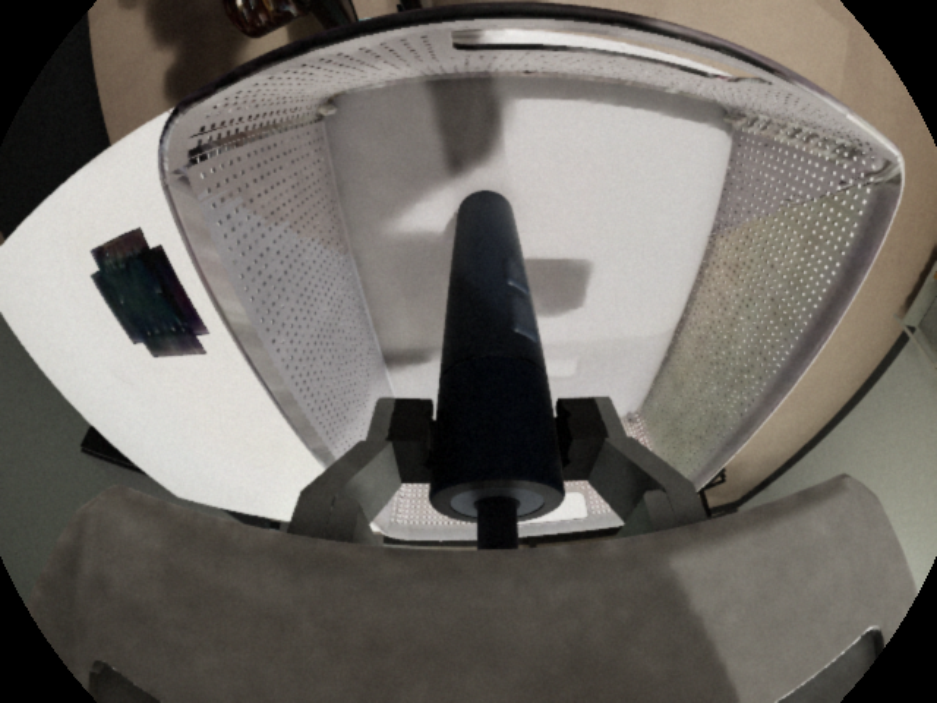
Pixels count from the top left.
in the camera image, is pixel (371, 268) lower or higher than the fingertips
higher

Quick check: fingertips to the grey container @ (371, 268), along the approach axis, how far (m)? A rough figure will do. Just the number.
0.15

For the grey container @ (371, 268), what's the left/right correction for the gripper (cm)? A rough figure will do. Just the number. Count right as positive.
-7

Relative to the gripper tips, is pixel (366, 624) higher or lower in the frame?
lower

